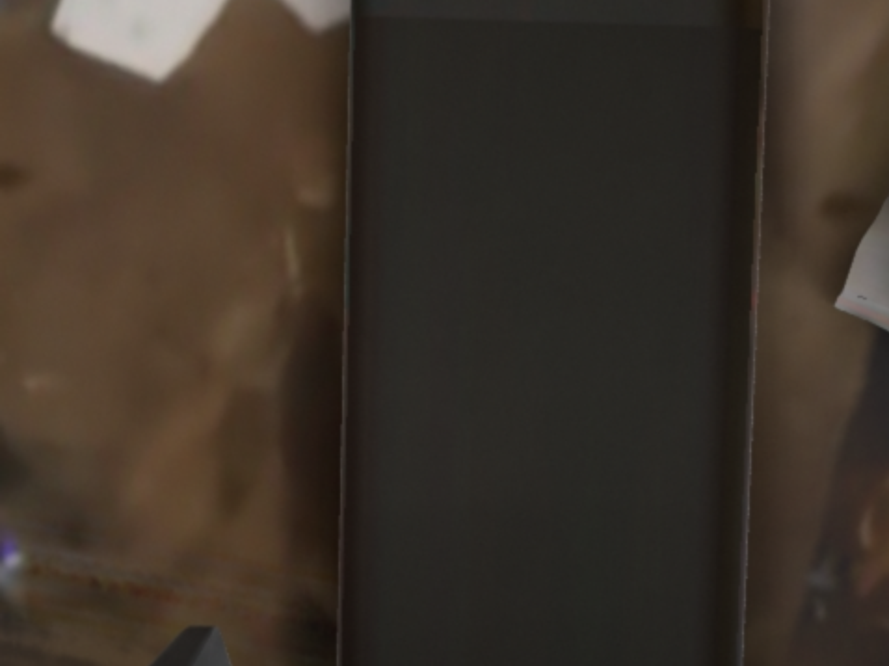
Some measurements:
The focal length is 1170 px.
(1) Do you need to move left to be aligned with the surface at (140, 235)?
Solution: Yep.
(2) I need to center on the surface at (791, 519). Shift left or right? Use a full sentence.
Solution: The surface at (791, 519) lies to the gripper's right.
